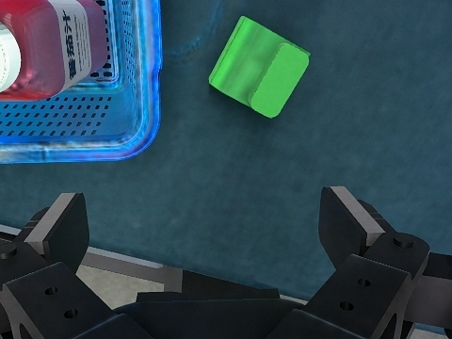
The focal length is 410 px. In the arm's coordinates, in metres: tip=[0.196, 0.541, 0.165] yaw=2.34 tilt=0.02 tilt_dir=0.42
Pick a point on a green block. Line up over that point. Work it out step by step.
Green block: at (271, 71)
Where the gripper would land: (201, 89)
Offset right in the image ≈ 0.056 m
Offset up in the image ≈ 0.024 m
Image right, in the arm's axes = (cos(yaw), sin(yaw)) = (cos(2.34), sin(2.34)) = (-0.696, 0.718)
Image up, in the arm's axes = (-sin(yaw), cos(yaw)) = (-0.718, -0.696)
Move = offset right * image right + offset up * image up = 0.056 * (-0.696, 0.718) + 0.024 * (-0.718, -0.696) = (-0.056, 0.024) m
New position = tip + move = (0.196, 0.541) + (-0.056, 0.024) = (0.140, 0.565) m
Length of the move = sqrt((-0.056)^2 + 0.024^2) = 0.061 m
Lined up before moving (within 0.02 m)? 0.061 >= 0.02, so no
